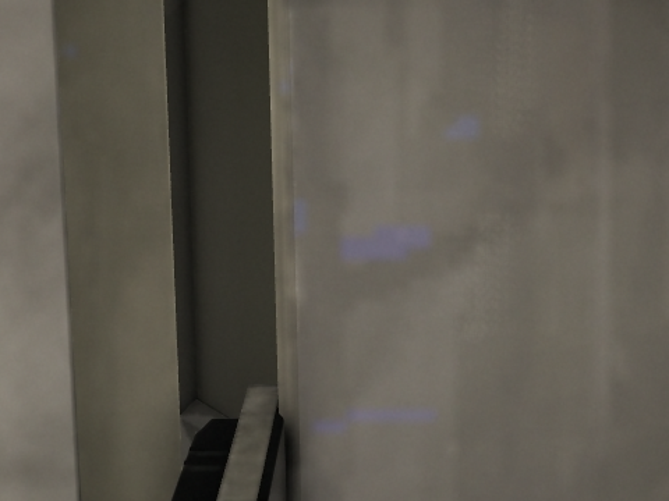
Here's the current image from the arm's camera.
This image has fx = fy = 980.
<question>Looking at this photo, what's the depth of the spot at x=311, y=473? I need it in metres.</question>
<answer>0.135m.</answer>
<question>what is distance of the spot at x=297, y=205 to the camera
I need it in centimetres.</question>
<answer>Maybe 13.1cm.</answer>
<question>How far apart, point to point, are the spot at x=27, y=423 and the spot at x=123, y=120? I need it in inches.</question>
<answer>My estimate is 2.0in.</answer>
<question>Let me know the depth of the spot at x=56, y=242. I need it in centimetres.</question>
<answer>The depth is 12.5cm.</answer>
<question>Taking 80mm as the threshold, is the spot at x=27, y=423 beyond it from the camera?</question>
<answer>yep</answer>
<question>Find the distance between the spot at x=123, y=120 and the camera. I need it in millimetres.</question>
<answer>About 152mm.</answer>
